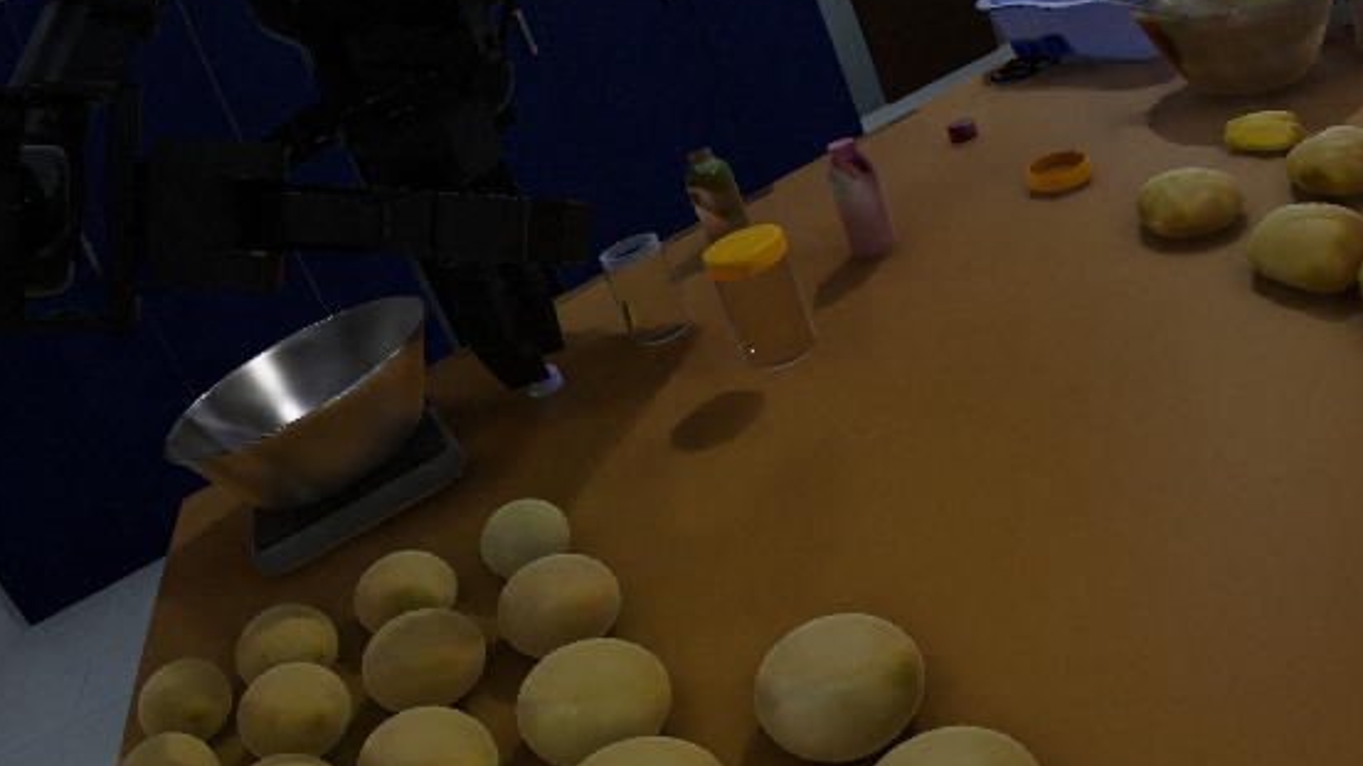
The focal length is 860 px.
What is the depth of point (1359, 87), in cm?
43.0
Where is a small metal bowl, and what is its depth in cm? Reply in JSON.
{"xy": [272, 405], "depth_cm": 57.7}
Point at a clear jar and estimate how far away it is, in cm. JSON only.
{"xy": [642, 286], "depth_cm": 53.4}
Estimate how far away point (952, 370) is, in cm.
37.7
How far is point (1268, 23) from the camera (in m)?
0.446
